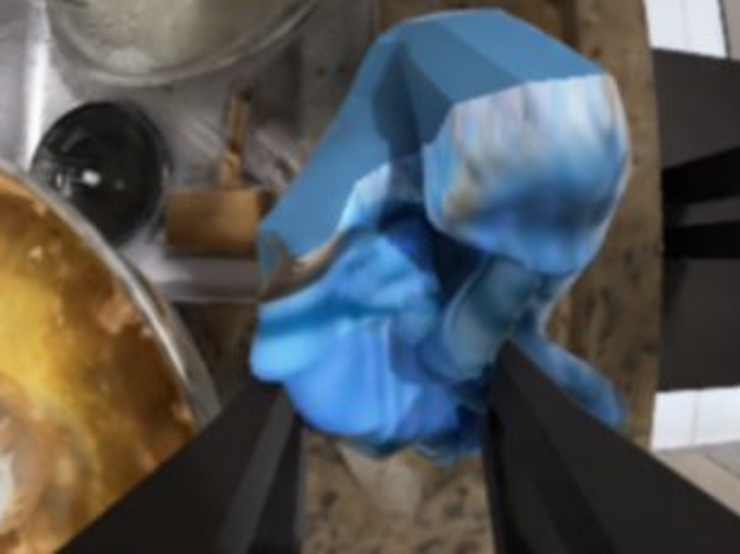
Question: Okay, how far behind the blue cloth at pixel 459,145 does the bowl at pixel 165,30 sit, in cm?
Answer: 30.7 cm

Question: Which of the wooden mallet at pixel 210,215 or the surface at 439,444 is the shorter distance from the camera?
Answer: The surface at 439,444

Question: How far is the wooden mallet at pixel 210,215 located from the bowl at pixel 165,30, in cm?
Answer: 14.2 cm

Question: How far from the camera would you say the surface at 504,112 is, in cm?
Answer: 7.3 cm

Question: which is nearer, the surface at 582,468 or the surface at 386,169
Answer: The surface at 582,468

